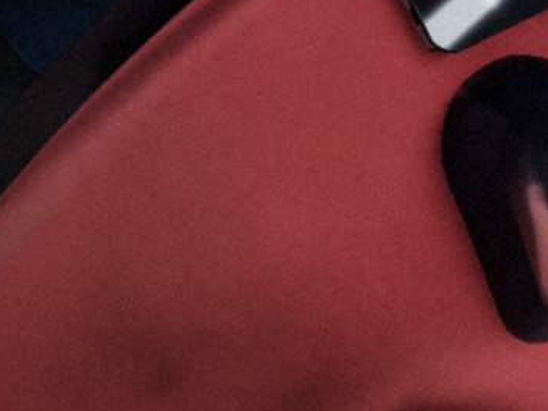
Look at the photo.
The spot at (318,273) is how far from the spot at (419,115) in millimetres? Just the number.
69
From this vantage point, how far off is the spot at (323,16) in millimetres? Just the number.
154
The spot at (419,115) is how far from the camera in millimetres? Just the number.
163
Find the distance between the spot at (432,44) and the spot at (421,38). Answer in millimetres. Just the number.
6
Compute the norm of the vector from the spot at (522,262) to the spot at (323,16). Answer in millimetres. Just the number.
112
